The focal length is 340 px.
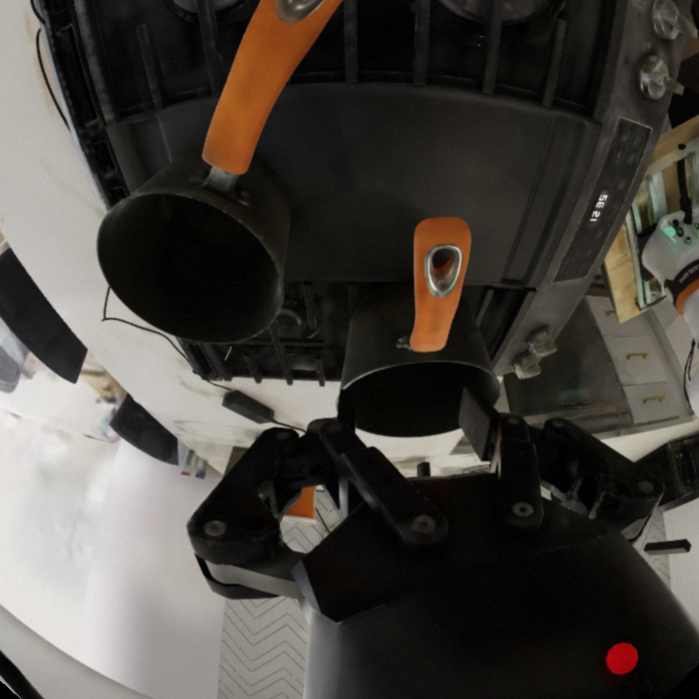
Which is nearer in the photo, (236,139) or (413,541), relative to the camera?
(413,541)

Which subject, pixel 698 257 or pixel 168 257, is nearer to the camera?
pixel 168 257

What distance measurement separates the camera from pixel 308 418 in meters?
0.82

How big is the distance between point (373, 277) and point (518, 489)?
344 mm

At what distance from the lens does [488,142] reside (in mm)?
251

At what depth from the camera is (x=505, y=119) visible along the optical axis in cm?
23.0

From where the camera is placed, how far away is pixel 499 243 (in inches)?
13.60

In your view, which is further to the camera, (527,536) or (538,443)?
(538,443)

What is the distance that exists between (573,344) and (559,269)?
3.869 ft

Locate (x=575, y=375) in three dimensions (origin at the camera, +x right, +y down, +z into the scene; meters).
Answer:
(0.963, 0.126, 1.222)

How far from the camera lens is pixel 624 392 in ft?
3.77

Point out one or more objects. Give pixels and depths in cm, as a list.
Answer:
- range knob (645, 94): 18.3 cm
- black stovetop (592, 111): 20.3 cm
- dark pot (405, 357): 31.3 cm

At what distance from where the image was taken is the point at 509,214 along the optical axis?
313 mm

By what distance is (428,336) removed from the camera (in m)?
0.23

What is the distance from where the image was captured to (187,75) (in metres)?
0.23

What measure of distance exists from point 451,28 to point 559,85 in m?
0.13

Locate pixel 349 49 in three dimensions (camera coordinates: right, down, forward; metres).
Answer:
(0.001, -0.232, 0.190)

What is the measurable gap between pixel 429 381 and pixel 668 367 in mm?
1728
